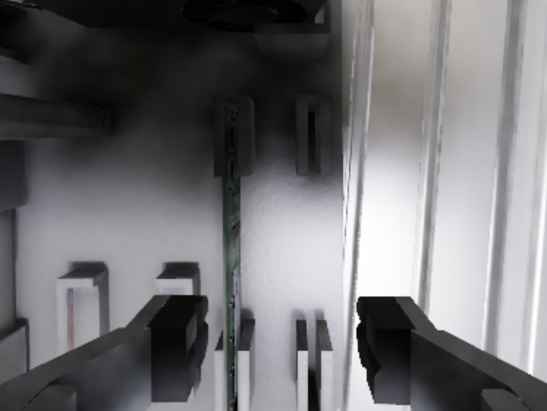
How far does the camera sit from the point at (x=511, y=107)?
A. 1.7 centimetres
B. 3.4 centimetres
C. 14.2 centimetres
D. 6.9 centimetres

C.

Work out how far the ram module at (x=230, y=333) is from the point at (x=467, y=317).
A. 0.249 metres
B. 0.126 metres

B.

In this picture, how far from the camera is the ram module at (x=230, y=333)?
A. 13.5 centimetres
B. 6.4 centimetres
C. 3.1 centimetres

A.

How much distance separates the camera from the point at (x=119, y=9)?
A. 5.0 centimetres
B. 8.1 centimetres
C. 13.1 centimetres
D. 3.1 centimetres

B.

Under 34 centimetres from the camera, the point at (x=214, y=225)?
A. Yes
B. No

A.

